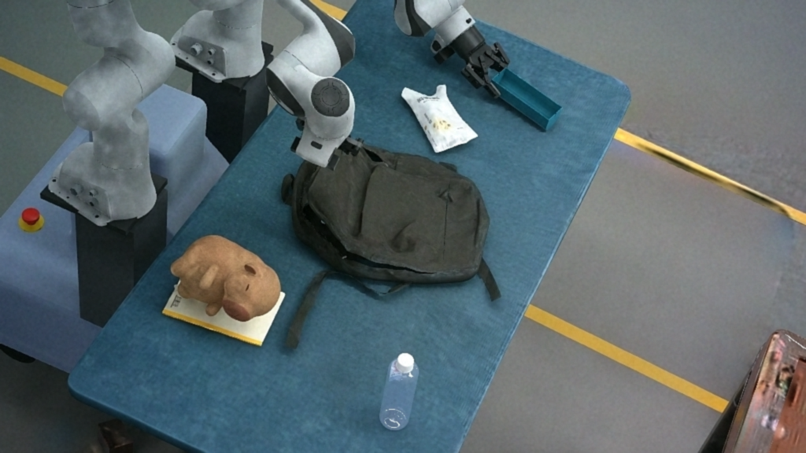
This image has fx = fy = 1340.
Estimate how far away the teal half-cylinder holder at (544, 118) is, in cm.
319.8
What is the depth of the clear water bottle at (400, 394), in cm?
246.4
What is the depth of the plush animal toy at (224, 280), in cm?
260.2
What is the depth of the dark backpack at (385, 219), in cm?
285.7
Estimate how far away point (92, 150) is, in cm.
273.2
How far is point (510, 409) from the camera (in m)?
3.561
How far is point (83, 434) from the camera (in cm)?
331.9
